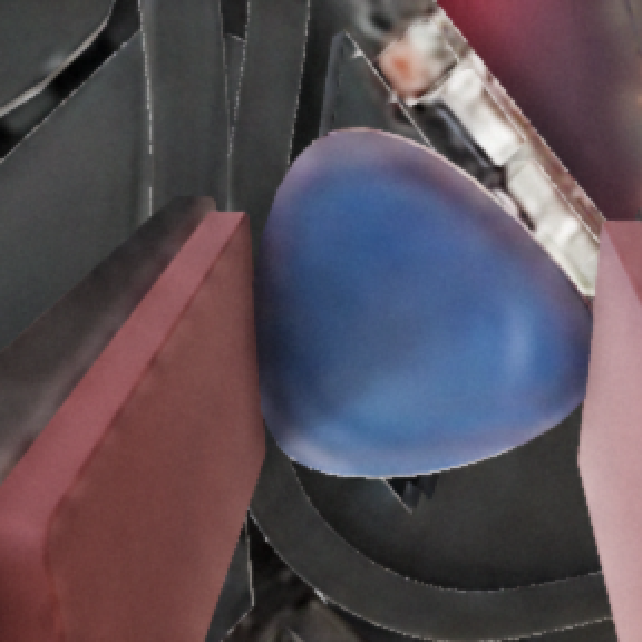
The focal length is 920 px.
- the blue pry pick - width: 0.03 m.
- the blue pry pick distance to camera: 0.08 m.
